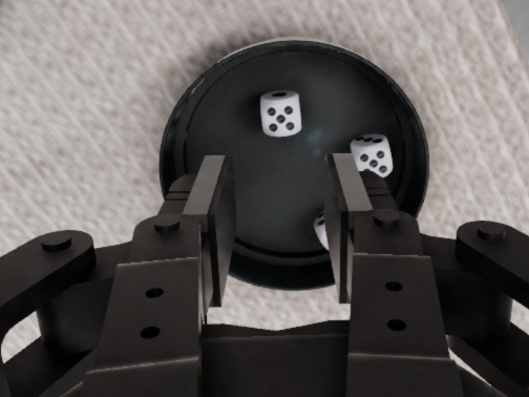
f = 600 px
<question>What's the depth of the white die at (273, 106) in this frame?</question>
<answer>About 0.177 metres</answer>
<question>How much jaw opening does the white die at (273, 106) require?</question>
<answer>About 0.011 metres</answer>
